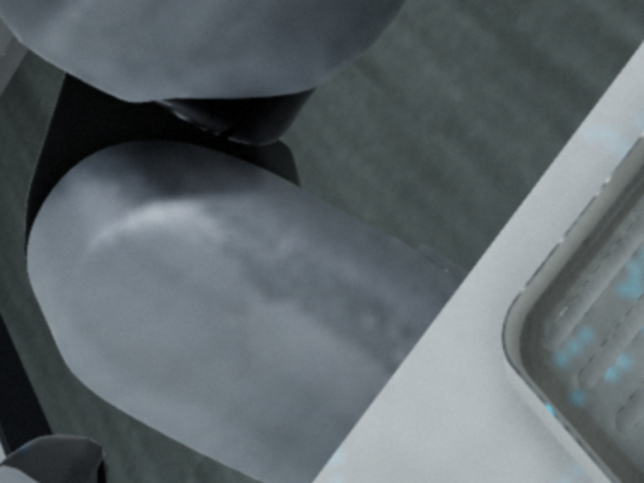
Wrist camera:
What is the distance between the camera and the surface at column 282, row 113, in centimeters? Maybe 42 cm.
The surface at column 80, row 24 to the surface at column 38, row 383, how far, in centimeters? My estimate is 146 cm.
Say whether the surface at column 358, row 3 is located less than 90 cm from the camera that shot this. yep
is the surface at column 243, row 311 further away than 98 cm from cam nope
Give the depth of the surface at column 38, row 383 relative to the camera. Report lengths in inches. Roughly 69 in from the viewpoint.
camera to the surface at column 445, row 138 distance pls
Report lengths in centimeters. Close to 132 cm.
